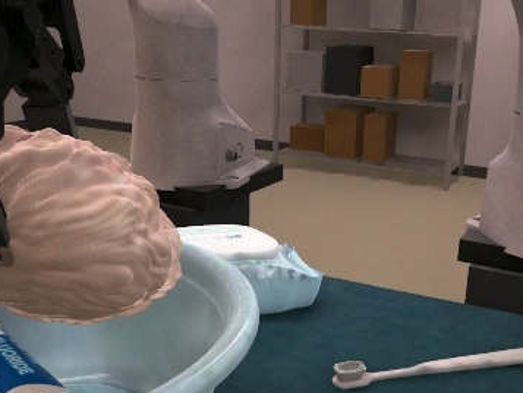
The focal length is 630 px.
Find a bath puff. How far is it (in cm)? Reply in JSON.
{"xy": [100, 242], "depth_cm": 28.5}
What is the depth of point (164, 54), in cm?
79.0
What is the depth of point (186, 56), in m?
0.795
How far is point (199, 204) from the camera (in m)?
0.812
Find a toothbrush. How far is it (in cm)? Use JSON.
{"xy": [349, 376], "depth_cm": 42.8}
